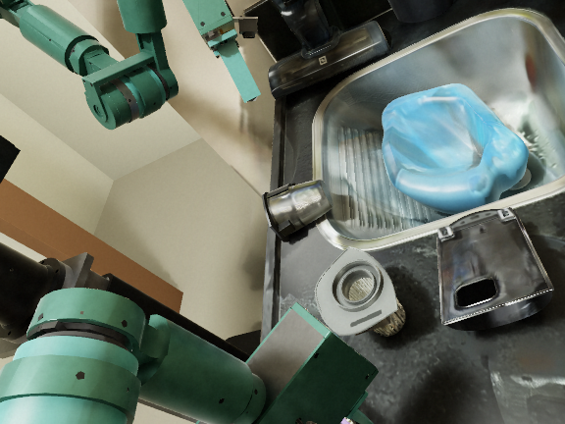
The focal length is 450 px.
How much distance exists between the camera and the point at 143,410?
1.951 m

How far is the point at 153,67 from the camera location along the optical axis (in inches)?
27.95

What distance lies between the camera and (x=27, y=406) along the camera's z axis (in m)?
0.186

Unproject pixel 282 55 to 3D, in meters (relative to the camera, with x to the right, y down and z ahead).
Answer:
(0.002, -0.372, 1.080)

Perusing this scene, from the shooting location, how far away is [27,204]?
5.601ft

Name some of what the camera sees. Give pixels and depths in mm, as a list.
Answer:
- dark stick vacuum (345,54): 907 mm
- blue plastic bag (450,164): 794 mm
- translucent dark dust container (500,254): 448 mm

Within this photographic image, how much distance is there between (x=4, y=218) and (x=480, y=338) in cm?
162.0

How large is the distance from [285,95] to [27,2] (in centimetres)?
49.1

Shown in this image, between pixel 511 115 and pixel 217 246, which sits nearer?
pixel 511 115

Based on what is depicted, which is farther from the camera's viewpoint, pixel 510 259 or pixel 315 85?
pixel 315 85

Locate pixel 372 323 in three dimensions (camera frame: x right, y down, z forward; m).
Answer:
(0.094, 0.116, 0.467)

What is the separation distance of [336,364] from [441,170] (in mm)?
534

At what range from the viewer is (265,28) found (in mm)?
1032

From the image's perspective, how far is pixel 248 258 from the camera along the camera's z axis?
7.001ft

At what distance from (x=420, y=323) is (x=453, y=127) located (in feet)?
1.441

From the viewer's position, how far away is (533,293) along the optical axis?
15.22 inches

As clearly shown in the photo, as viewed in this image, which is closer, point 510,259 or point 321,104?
point 510,259

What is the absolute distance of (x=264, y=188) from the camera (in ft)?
4.819
